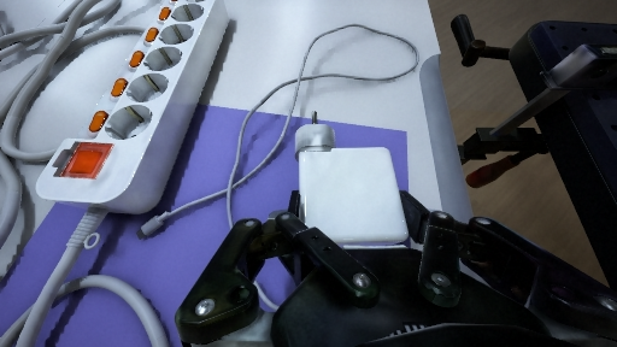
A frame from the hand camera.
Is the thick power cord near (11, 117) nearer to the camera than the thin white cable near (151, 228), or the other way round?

The thin white cable, it seems.

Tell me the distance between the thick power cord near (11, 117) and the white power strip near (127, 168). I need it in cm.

It comes to 20.4 centimeters.

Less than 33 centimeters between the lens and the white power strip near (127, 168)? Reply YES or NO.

YES.

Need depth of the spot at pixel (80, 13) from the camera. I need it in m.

Close to 0.280 meters.

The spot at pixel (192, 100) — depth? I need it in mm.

Depth: 233 millimeters.

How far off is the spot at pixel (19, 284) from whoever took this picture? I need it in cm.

16.8 centimeters.

